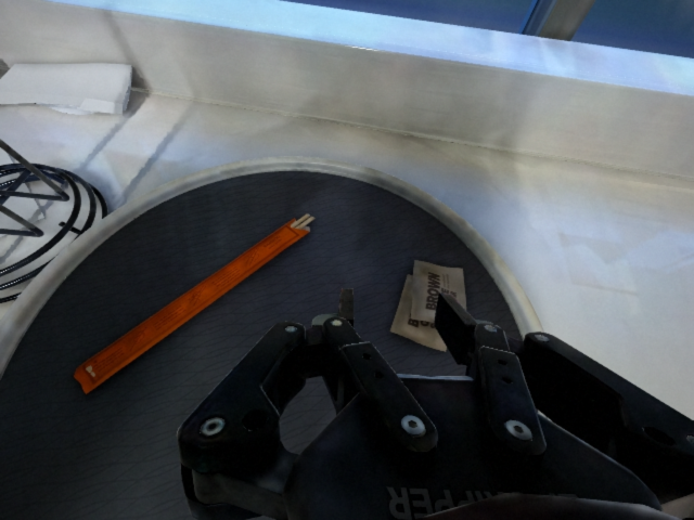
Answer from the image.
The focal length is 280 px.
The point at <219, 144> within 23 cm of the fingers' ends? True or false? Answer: false
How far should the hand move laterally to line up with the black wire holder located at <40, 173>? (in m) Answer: left 0.297 m
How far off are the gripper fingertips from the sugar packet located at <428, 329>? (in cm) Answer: 9.7 cm
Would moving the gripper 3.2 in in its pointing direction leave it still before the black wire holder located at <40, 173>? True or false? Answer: true
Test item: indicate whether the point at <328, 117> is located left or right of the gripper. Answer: left
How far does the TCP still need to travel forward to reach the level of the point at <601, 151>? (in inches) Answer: 10.3 in
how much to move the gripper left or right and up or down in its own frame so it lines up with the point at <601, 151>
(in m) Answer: right 0.319 m, up 0.103 m
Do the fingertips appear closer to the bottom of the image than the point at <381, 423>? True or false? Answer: false
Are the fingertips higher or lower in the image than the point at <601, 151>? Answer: lower
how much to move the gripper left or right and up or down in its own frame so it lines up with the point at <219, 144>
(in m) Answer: left 0.202 m, up 0.111 m
